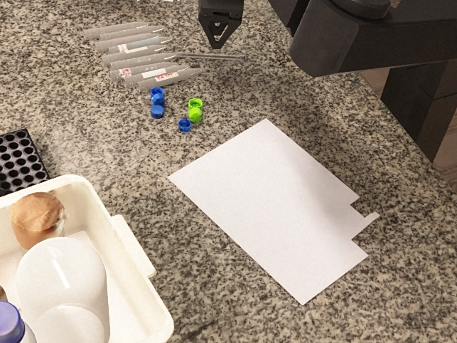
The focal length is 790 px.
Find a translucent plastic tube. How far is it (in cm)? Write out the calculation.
Position in the image: (128, 33)
Edge pixels: (98, 37), (165, 27)
Apparent span = √((165 − 98)² + (37 − 27)²) = 68 px
Physical span ≈ 12.1 cm
Depth = focal length × physical span / apparent span = 790 × 12.1 / 68 = 140.6 cm
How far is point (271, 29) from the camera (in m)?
1.428
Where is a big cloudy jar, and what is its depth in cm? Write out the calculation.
Position in the image: (67, 302)
Edge pixels: (21, 306), (107, 300)
Apparent span = √((107 − 21)² + (306 − 300)²) = 86 px
Physical span ≈ 10.0 cm
Depth = focal length × physical span / apparent span = 790 × 10.0 / 86 = 91.9 cm
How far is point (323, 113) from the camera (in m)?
1.316
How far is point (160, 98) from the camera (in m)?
1.279
